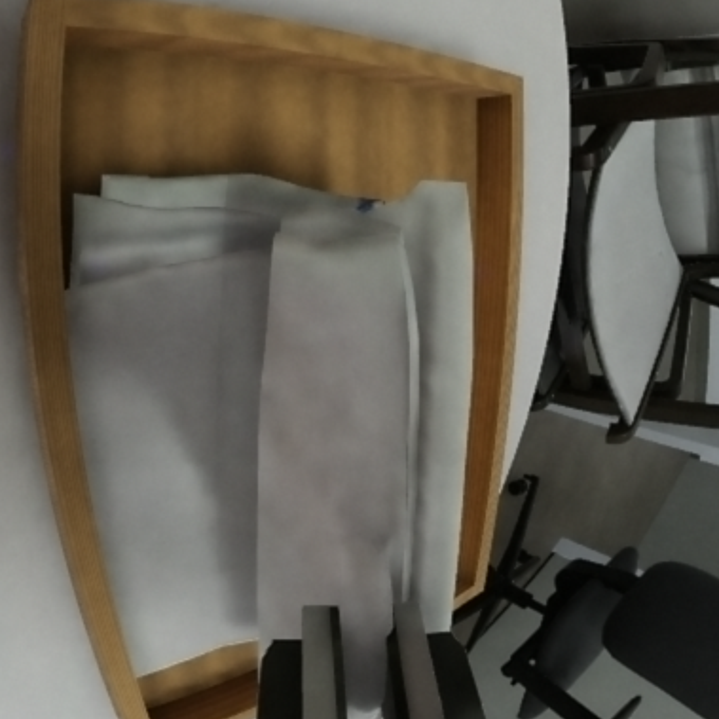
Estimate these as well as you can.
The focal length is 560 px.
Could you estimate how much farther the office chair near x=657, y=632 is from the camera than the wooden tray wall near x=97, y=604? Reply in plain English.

The office chair near x=657, y=632 sits 955 mm further back.

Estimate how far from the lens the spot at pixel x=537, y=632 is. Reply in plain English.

1323 mm, roughly.

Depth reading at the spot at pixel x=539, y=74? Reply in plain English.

It's 231 mm away.

